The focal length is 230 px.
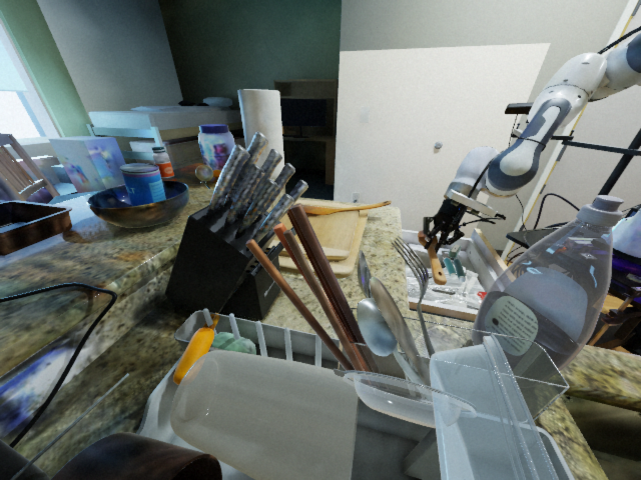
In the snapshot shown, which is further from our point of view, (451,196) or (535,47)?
(535,47)

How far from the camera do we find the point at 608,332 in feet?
3.960

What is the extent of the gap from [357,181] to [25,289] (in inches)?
79.27

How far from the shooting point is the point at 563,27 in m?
1.339

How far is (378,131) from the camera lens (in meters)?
1.852

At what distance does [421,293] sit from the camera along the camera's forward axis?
213mm

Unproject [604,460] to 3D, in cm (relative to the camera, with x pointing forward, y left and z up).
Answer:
(38.6, -48.1, -37.4)

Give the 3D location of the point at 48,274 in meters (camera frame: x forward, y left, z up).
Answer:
(0.372, 0.443, -0.056)

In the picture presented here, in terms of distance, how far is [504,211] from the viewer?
189.9 cm

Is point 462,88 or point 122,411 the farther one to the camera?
point 462,88

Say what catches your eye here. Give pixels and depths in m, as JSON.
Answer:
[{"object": "translucent plastic container", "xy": [491, 443], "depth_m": 0.109}, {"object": "spoon", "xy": [379, 332], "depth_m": 0.180}, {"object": "small clear bowl", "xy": [394, 397], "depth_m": 0.149}, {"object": "dark rectangular container", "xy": [49, 220], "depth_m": 0.459}, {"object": "chopstick", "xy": [317, 253], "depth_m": 0.191}]

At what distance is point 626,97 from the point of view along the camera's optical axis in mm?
1361

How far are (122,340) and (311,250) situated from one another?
16.94 inches

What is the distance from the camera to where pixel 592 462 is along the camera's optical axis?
26.8 cm

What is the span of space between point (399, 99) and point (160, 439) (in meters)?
2.086

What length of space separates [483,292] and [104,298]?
0.880 meters

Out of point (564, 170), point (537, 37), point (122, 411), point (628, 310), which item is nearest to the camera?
point (122, 411)

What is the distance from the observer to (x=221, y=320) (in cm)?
33.5
